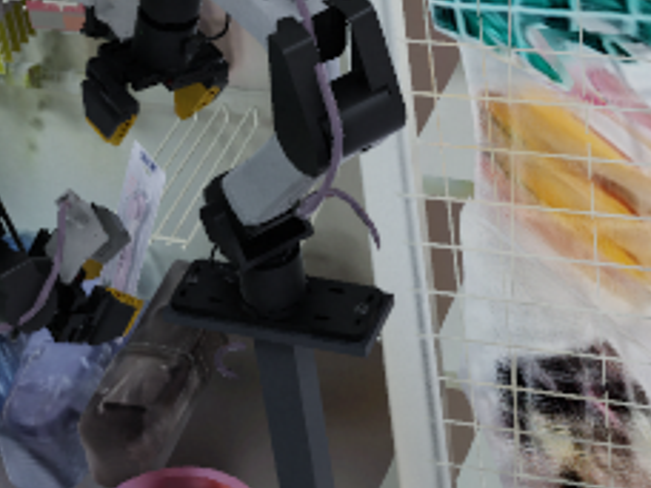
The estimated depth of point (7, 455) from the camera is 2.51 m.
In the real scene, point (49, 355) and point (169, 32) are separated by 0.79 m, point to point.
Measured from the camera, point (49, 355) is 2.57 m away.
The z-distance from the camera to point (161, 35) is 1.87 m.
